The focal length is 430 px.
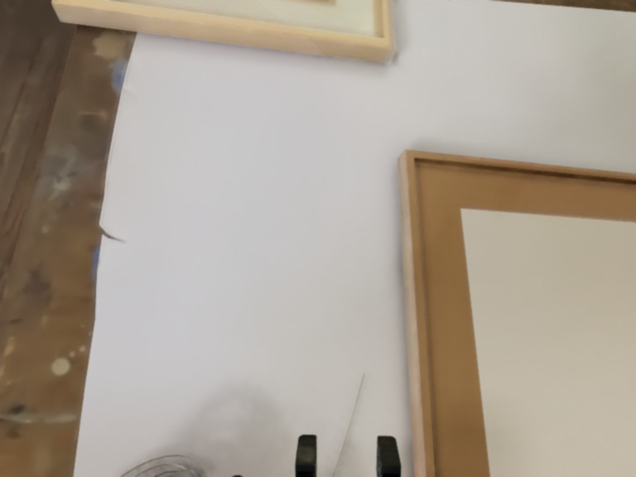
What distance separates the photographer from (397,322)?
29.9cm

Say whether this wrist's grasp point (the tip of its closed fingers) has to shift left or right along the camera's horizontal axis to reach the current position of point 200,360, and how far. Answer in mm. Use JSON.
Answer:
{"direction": "left", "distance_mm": 87}

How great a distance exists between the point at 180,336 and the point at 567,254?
0.29 meters

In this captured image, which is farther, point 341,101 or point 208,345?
point 341,101

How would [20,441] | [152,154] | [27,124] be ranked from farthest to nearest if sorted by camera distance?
[27,124] → [152,154] → [20,441]

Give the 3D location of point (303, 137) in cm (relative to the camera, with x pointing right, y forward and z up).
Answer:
(-1.1, 33.3, 7.9)

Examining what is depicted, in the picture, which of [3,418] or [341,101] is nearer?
[3,418]

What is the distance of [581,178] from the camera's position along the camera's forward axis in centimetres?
35.0

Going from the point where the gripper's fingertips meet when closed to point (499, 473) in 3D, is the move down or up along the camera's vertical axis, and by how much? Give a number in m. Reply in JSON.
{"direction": "down", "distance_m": 0.050}

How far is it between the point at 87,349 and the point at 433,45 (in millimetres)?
369

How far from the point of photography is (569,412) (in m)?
0.28

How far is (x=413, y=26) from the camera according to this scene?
390mm

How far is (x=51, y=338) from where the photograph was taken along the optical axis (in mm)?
259

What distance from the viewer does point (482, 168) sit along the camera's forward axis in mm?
336

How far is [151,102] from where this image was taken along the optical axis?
32.1 cm

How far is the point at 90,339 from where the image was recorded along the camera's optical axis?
263 millimetres

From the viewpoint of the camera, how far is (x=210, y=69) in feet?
1.11

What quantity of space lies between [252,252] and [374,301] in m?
0.09

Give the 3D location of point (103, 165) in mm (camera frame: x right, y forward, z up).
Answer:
(-151, 299, 52)

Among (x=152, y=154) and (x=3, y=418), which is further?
(x=152, y=154)

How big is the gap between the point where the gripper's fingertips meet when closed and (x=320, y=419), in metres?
0.09

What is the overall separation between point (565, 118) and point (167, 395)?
1.305ft

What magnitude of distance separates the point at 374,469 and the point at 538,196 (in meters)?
0.24

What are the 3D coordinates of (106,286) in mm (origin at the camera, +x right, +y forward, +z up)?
(-136, 274, -31)

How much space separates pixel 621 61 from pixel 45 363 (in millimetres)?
554

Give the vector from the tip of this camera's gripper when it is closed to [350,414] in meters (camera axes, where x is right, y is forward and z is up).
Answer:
(0.009, 0.088, -0.018)

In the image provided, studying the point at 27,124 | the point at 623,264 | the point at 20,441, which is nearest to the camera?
the point at 20,441
